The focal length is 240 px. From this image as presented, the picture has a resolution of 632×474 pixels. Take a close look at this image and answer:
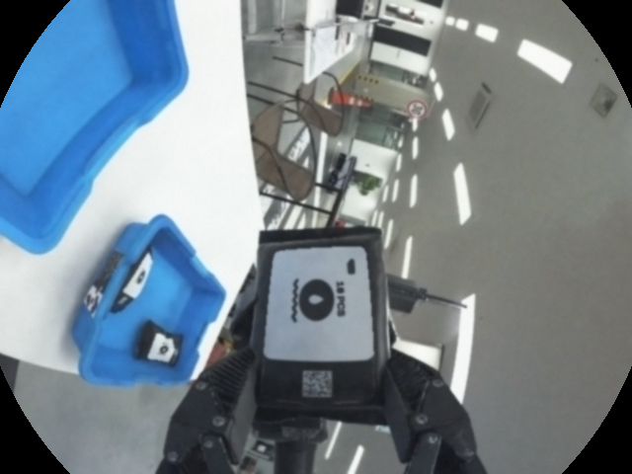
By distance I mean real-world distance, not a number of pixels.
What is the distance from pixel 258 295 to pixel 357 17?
4.379 ft

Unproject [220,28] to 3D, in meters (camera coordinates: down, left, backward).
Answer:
(-0.351, 0.160, -0.261)

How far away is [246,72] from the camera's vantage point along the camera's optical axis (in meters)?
1.450

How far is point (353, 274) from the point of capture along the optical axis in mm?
125

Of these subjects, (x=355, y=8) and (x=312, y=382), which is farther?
(x=355, y=8)

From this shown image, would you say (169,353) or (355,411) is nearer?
(355,411)

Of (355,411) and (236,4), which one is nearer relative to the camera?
(355,411)

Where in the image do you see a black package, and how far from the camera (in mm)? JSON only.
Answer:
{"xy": [332, 371], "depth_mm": 98}

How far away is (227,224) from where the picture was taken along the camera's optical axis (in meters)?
0.573

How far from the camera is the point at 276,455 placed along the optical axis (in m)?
0.274

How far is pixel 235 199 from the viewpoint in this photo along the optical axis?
57.4 centimetres

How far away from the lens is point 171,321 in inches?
16.33

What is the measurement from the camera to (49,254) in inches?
5.37

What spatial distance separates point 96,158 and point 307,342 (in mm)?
222

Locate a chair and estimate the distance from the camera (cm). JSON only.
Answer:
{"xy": [269, 132], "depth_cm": 136.8}

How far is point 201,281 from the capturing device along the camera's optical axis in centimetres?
43.5

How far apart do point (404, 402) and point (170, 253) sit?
0.377 meters

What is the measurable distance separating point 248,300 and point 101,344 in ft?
1.046

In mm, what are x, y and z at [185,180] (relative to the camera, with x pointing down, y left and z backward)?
(-99, 229, -360)
